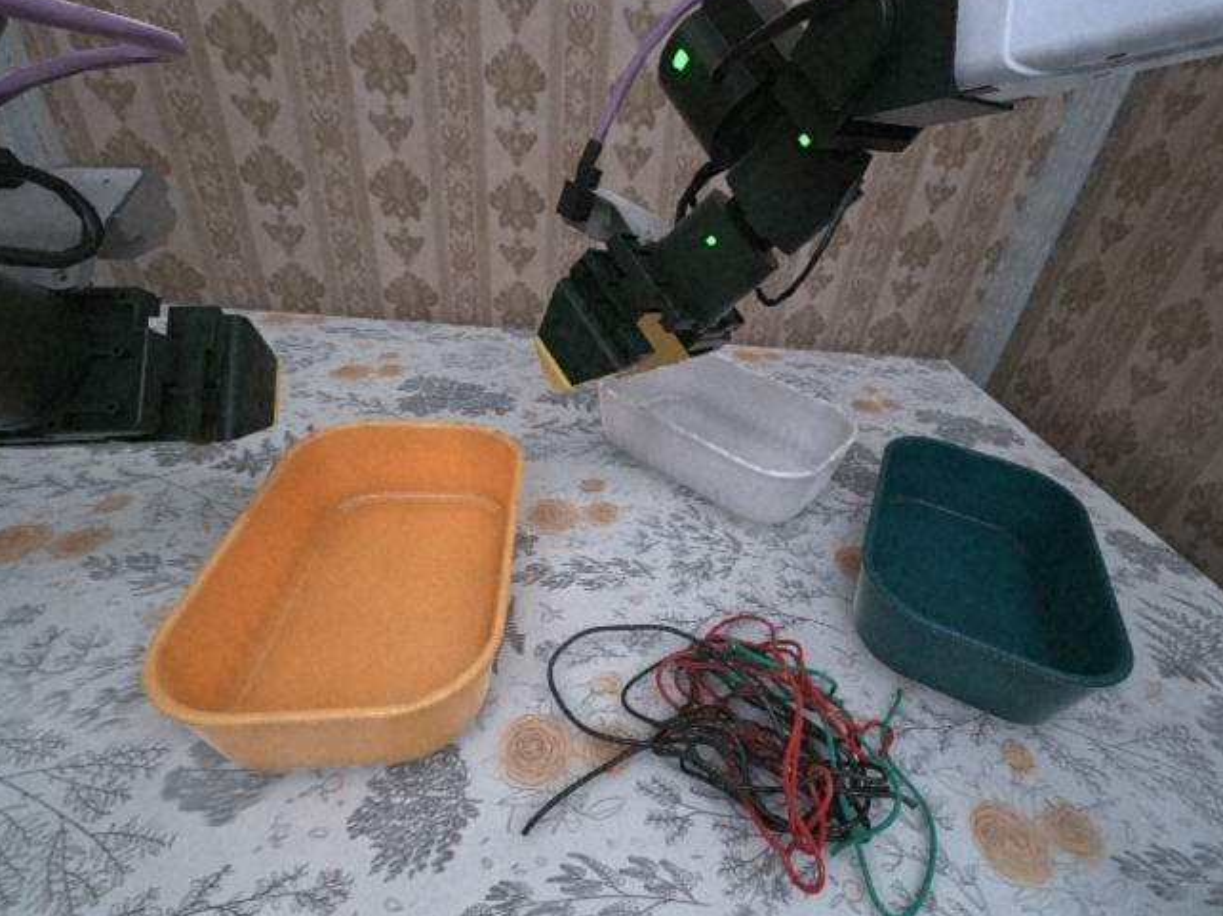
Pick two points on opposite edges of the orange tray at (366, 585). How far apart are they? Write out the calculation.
True size ≈ 16.6 cm
Edge pixels: (194, 577), (506, 613)
Size in the image = √((506 - 194)² + (613 - 577)²) = 314 px
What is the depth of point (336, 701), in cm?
32.4
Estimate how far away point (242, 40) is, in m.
0.602
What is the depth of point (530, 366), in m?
0.706
